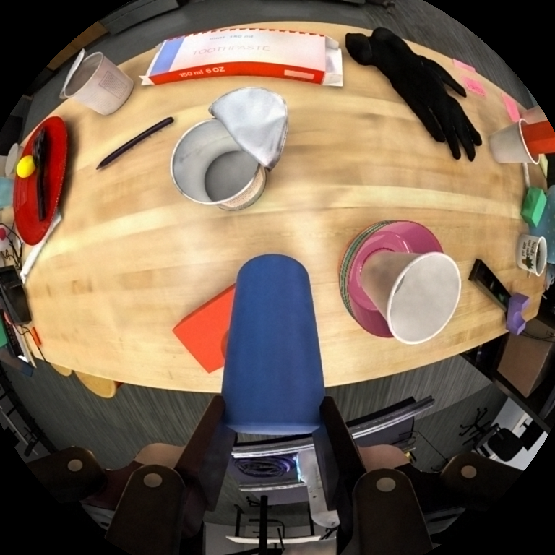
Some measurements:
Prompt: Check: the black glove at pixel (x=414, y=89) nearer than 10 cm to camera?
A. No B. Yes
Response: A

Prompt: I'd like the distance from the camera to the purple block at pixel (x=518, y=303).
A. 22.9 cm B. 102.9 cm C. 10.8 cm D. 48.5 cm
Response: A

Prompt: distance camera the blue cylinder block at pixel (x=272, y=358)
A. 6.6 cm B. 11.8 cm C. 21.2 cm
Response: A

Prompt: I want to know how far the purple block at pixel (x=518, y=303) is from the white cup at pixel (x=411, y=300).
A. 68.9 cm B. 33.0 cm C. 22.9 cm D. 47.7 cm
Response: B

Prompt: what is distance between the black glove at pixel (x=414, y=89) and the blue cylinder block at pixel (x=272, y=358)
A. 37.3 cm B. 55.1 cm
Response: A

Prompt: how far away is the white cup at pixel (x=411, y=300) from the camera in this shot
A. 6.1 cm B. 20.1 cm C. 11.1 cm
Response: B

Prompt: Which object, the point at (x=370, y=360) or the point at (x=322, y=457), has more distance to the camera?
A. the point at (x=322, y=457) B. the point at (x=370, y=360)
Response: B

